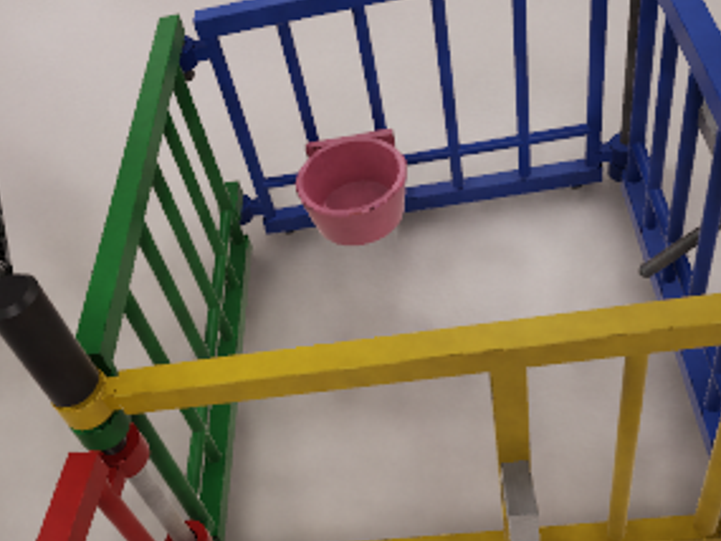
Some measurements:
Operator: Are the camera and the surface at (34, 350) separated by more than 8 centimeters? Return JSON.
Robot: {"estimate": true}
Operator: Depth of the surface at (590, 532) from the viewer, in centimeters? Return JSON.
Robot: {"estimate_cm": 25.6}
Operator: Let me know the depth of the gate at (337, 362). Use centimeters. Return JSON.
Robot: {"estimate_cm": 18.8}
